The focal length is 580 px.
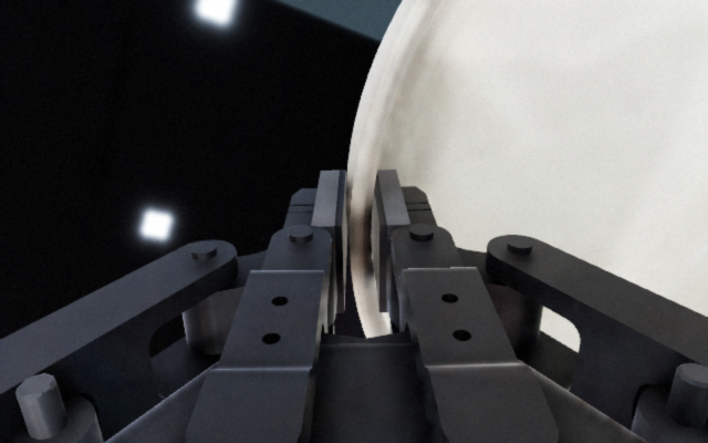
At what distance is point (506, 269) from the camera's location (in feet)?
0.346

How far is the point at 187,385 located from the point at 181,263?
0.032 m

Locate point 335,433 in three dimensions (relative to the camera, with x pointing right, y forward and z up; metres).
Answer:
(-0.002, 0.070, -0.026)

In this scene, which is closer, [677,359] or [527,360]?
[677,359]

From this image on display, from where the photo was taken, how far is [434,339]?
0.252ft

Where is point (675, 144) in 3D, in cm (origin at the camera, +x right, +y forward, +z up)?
(11.7, 21.1, 2.8)

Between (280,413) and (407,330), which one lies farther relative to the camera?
(407,330)

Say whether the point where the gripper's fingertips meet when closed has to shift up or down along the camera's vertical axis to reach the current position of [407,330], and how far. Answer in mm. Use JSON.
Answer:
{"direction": "down", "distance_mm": 20}

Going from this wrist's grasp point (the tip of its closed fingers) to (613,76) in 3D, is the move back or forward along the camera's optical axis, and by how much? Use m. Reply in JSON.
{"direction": "forward", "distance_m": 0.033}

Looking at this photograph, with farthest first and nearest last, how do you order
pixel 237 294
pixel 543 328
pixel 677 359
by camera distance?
pixel 543 328 > pixel 237 294 > pixel 677 359

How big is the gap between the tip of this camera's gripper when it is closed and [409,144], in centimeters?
2.8

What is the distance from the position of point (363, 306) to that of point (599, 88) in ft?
0.355

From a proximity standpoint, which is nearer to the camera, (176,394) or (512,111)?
(176,394)

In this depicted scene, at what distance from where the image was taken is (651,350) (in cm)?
8.5

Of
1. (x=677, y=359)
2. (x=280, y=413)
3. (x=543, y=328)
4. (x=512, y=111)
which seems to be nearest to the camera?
(x=280, y=413)

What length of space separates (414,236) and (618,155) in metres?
0.123

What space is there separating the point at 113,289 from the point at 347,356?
0.044 meters

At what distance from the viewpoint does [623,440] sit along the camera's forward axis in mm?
69

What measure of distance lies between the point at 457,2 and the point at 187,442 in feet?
0.431

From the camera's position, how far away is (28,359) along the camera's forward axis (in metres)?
0.082

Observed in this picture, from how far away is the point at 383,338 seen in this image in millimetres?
89

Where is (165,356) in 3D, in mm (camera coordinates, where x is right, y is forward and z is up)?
(-37, 113, -26)

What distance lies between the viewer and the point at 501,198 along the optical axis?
0.618 ft

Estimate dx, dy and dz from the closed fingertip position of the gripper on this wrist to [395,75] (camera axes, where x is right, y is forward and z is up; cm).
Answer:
(0.8, -3.1, 2.9)

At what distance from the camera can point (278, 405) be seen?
6.3 cm

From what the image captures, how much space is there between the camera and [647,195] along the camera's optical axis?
8.51 inches
